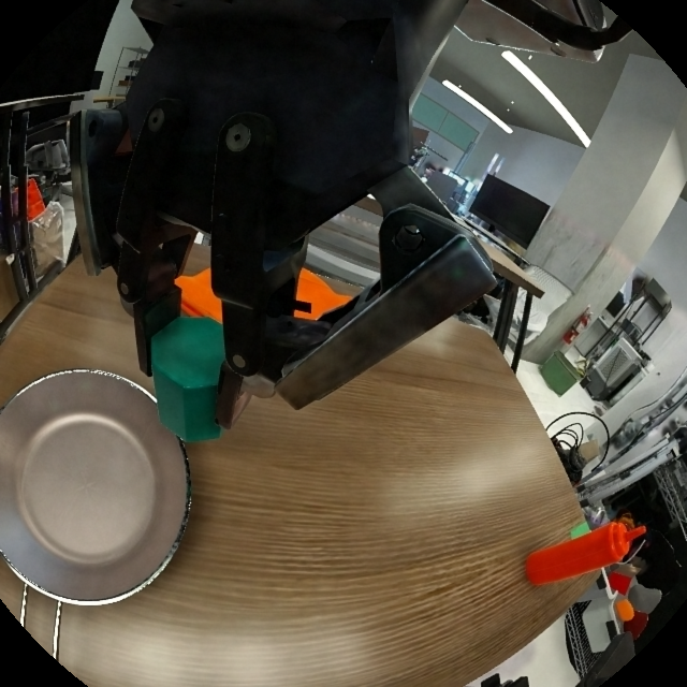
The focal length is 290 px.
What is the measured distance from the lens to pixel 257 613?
10.5 centimetres

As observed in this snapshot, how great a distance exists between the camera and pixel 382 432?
0.236 meters

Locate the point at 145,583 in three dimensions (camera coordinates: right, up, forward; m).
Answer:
(-0.087, -0.106, 0.078)

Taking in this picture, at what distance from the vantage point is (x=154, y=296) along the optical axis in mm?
90

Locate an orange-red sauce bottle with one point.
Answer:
(601, 541)

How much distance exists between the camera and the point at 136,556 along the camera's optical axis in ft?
0.309

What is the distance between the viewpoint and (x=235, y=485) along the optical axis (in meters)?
0.157

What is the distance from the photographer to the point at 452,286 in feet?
0.162

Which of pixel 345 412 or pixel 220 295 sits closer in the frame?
pixel 220 295

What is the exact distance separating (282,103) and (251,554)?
7.48 inches

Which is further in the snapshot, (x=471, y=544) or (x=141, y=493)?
(x=471, y=544)

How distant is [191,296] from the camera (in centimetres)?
22.6

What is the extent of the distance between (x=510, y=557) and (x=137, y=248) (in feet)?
1.034

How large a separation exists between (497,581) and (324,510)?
0.160 m

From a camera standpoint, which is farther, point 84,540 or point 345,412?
point 345,412

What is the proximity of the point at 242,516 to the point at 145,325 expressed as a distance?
0.396ft

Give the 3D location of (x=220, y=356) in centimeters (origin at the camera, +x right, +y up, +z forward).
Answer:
(-4.7, -0.5, 10.5)

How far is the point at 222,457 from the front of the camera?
16.6cm

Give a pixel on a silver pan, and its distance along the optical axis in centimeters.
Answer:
[123,499], 11.6 centimeters
